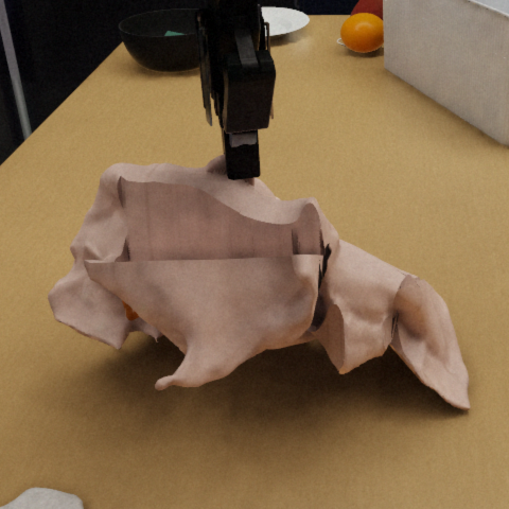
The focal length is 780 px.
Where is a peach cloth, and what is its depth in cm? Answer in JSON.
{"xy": [183, 286], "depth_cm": 45.2}
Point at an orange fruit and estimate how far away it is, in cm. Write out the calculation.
Position in the image: (365, 29)
Edge pixels: (362, 12), (362, 51)
Size in pixels = 51 - 12 = 39 px
True size ≈ 6.4 cm
Distance = focal length * true size / size in pixels = 780 * 6.4 / 39 = 128.0 cm
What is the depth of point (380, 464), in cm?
51.8
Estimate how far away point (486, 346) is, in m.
0.623
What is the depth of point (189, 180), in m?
0.493
